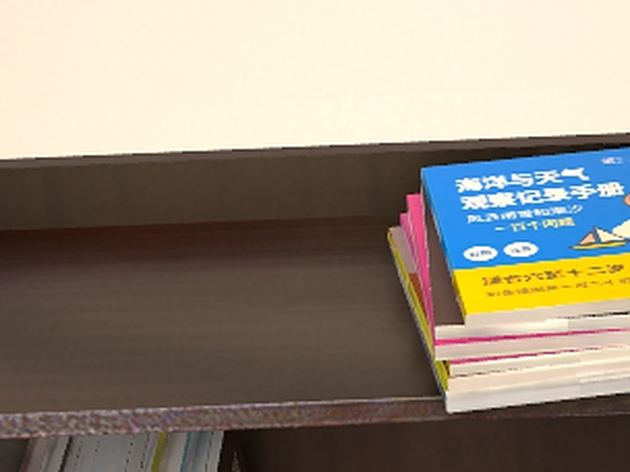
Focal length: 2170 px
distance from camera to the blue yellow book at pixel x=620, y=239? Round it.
1.4 meters
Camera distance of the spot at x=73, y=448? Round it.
1.6 meters
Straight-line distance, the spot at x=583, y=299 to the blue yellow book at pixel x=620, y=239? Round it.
0.1 meters
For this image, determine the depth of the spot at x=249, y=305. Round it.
1.5 meters
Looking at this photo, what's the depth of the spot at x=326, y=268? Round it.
1.6 meters
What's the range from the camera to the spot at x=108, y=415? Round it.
1.4 meters
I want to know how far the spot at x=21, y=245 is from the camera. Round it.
1.6 meters
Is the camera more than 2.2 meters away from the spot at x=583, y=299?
no
